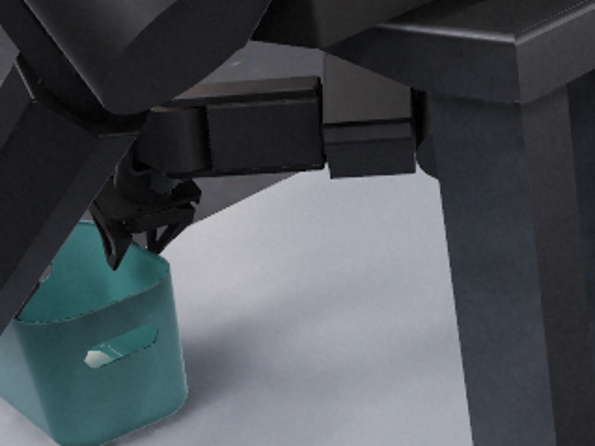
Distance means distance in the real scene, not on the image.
Straight-line distance, point (10, 234) to point (263, 426): fifty-nine centimetres.
The distance between the lens and point (263, 426) is one hundred fifty-six centimetres.
Out of point (10, 234) and point (357, 439), closest to the camera is point (10, 234).
The camera is separated from point (554, 58) by ninety-three centimetres.
In this image, the depth of point (125, 325) is roughly one hundred fifty-three centimetres.
From where the picture was taken, point (472, 84) is about ninety-four centimetres away.
The estimated depth of point (58, 426) from the camera is one hundred fifty-five centimetres.
